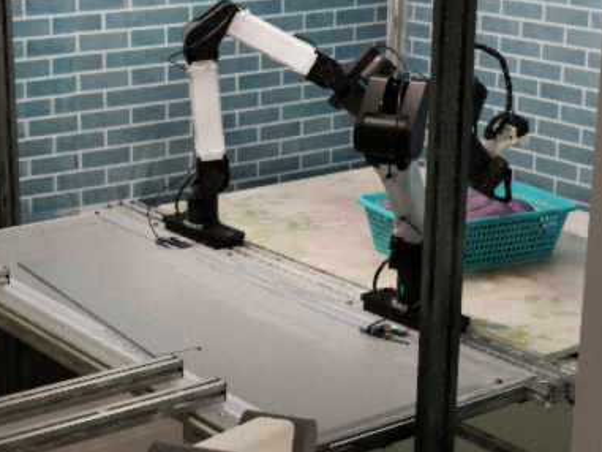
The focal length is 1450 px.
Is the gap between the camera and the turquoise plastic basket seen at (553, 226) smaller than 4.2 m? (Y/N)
Y
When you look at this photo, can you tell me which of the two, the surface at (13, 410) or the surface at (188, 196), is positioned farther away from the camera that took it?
the surface at (188, 196)
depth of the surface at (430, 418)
1.99 m
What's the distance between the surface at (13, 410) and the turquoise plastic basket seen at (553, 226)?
1.17 m
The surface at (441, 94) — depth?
1.89 m
